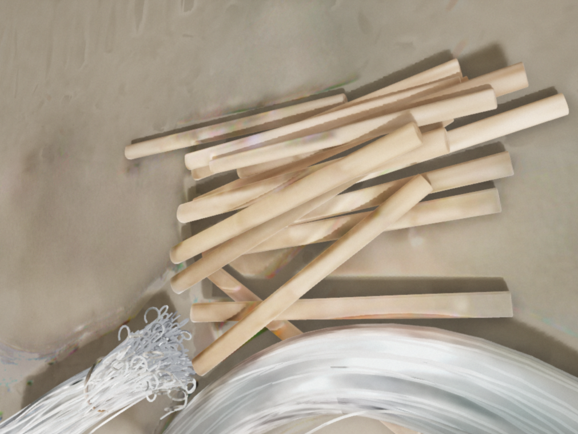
<question>how far between the point at (x=114, y=390) and the light brown wooden stick at (x=263, y=213)
Use centimetres.</question>
<answer>about 16.5 centimetres</answer>
<question>The point at (x=229, y=146) from the point at (x=491, y=163), distance? Use centimetres.</question>
<answer>about 19.5 centimetres</answer>
<question>what depth is the light brown wooden stick at (x=263, y=213) at
Use centimetres.</question>
<answer>about 32.9 centimetres</answer>
<question>Depth of the point at (x=127, y=370) from the viewer? Use centimetres.</question>
<answer>about 32.8 centimetres</answer>
<question>How far apart, point to point, are the point at (x=240, y=431) and the point at (x=258, y=194)? Use centimetres.</question>
<answer>about 16.2 centimetres</answer>
<question>which is deeper the point at (x=315, y=379) or the point at (x=258, y=194)</question>
<answer>the point at (x=258, y=194)</answer>
<question>Work out which of the point at (x=240, y=431) and the point at (x=229, y=146) is closer to the camera.</question>
<answer>the point at (x=240, y=431)</answer>
<question>Estimate depth: the point at (x=114, y=390). Use centimetres.</question>
<answer>about 33.4 centimetres</answer>
